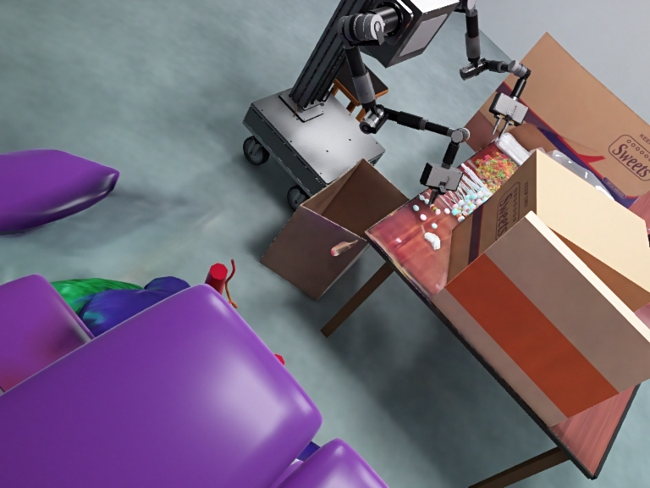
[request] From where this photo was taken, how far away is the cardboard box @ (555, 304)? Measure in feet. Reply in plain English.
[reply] 7 feet from the camera.
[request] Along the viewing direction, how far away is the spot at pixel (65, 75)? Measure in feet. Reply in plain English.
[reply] The depth is 10 feet.
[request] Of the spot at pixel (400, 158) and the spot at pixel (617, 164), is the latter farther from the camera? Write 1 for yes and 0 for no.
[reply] 0
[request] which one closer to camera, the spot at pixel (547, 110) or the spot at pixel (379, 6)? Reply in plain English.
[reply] The spot at pixel (379, 6), I think.
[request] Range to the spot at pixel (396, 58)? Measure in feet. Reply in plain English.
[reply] That's 8 feet.
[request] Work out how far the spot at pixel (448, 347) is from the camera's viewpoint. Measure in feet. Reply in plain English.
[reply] Somewhere near 10 feet.
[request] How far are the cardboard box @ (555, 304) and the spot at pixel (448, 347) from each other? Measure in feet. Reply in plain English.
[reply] About 4 feet, straight-line.
